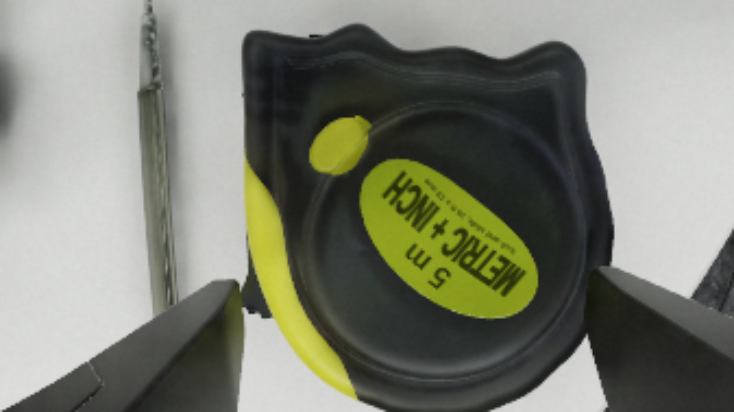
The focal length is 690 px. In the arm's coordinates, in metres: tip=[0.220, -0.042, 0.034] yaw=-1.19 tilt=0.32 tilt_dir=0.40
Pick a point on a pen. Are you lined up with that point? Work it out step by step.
Pen: pixel (155, 131)
Spot straight below the gripper: (412, 293)
Offset right in the picture: about -0.058 m
Offset up in the picture: about 0.033 m
Picture right, in the arm's axes = (cos(yaw), sin(yaw)) = (cos(-1.19), sin(-1.19)) = (0.372, -0.928)
Picture up, in the arm's axes = (-sin(yaw), cos(yaw)) = (0.928, 0.372)
Move = offset right * picture right + offset up * picture up = -0.058 * (0.372, -0.928) + 0.033 * (0.928, 0.372) = (0.009, 0.066) m
Goal = tip + move = (0.220, -0.042) + (0.009, 0.066) = (0.229, 0.024) m
Length of the move = sqrt(0.009^2 + 0.066^2) = 0.067 m
Lined up (within 0.02 m)? 0.067 >= 0.02, so no
